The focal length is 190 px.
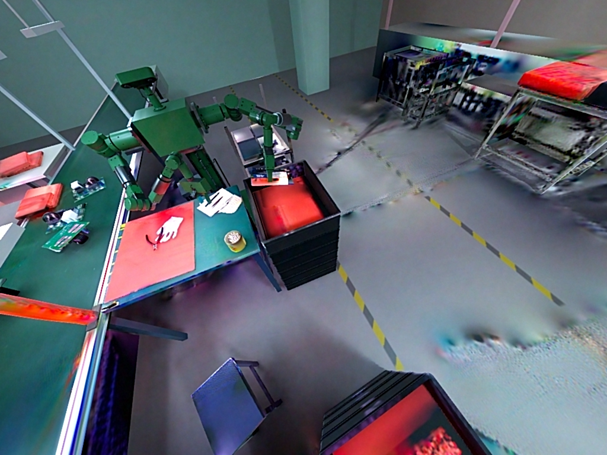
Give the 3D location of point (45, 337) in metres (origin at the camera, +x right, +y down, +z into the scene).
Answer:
(-1.122, 0.480, 0.822)

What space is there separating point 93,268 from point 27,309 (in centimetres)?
41.8

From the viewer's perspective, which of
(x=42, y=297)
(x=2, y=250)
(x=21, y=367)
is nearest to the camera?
(x=2, y=250)

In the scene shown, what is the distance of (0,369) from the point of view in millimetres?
765

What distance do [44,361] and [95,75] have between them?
215.9 cm

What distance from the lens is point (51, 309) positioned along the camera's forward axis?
697 mm

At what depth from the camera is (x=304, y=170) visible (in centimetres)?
136.6

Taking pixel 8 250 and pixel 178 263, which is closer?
pixel 8 250

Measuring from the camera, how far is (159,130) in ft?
3.358

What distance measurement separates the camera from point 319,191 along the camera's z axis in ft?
3.981

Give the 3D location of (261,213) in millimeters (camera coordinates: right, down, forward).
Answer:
(-271, -89, 1210)

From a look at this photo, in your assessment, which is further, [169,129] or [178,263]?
[169,129]

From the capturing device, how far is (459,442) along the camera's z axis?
607 millimetres

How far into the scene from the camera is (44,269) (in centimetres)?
104.7

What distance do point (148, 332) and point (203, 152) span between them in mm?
1253

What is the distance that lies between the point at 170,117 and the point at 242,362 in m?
1.380

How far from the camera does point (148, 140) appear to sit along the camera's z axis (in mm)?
1034
